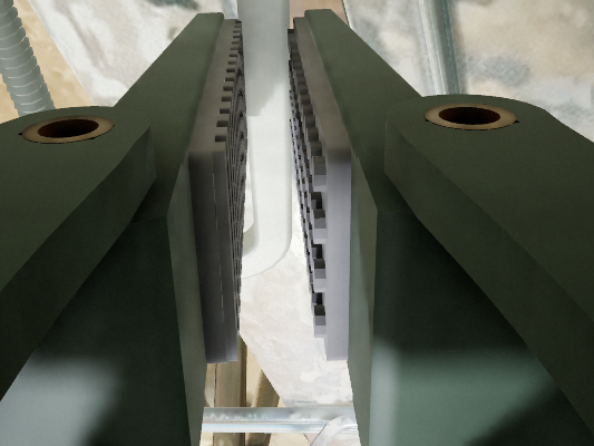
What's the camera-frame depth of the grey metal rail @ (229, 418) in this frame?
535 mm
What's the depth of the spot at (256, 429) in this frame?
542 mm
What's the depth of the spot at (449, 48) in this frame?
242 mm
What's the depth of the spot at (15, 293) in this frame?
29 mm
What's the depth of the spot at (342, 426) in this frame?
500 mm
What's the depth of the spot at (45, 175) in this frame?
39 mm
